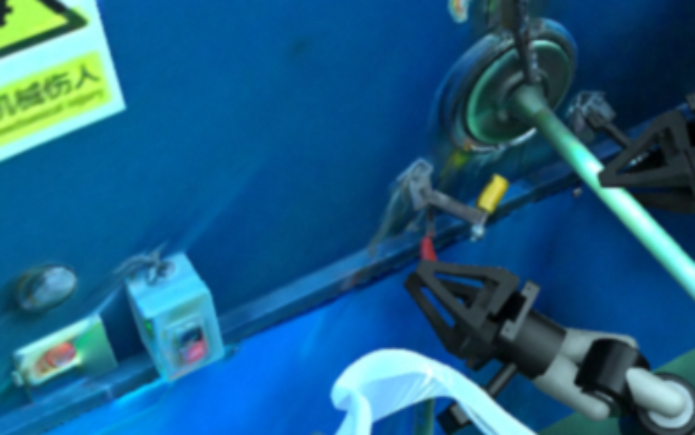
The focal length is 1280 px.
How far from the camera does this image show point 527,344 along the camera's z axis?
1.122m

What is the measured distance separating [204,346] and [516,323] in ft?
0.898

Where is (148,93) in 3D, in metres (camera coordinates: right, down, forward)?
(-0.150, -0.093, 0.980)

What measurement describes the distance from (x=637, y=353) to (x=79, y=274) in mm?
482

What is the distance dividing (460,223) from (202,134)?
0.327 m

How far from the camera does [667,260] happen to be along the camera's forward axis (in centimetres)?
103.0

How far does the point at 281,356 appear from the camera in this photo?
4.117 feet

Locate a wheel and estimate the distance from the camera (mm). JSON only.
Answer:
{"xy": [481, 64], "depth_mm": 1124}

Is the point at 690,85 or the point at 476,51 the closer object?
the point at 476,51

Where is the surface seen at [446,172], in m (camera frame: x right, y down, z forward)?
(0.095, -0.043, 1.227)

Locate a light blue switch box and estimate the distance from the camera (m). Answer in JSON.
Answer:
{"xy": [169, 285], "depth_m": 1.095}

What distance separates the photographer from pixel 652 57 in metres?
1.266

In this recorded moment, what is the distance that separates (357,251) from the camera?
124.1 centimetres

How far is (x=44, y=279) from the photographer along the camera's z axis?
1045 millimetres

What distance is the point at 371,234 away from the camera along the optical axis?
1.233m

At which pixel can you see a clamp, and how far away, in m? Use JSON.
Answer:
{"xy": [409, 176], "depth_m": 1.194}

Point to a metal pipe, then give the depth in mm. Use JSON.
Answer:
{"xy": [509, 99], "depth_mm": 1156}

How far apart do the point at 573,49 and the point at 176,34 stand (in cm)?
40.0

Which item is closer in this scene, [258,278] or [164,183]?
[164,183]

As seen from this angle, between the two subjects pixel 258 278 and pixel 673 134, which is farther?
pixel 258 278

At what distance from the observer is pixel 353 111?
1.105 meters
